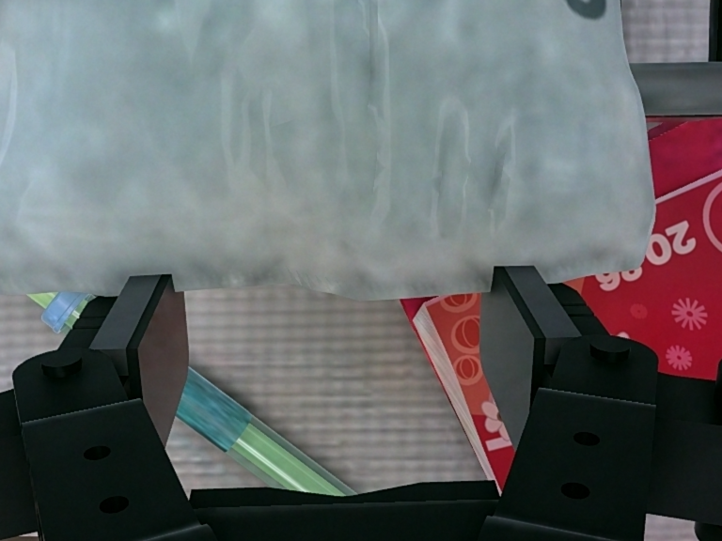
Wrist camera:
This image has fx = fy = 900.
distance from camera to the spot at <634, 502> (meters): 0.077
farther target (the spot at <685, 395>, the spot at <181, 166>): spot at <181, 166>
the spot at <325, 367> distance from viewpoint (meters): 0.522
